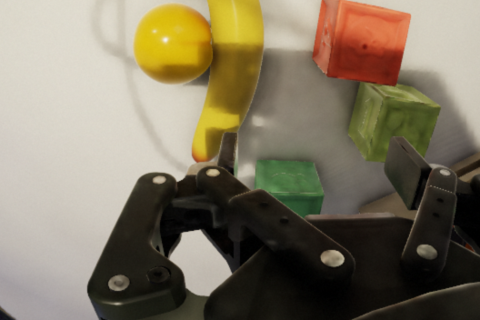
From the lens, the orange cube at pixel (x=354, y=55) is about 0.213m away.
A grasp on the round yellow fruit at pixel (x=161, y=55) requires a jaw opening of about 0.054m.
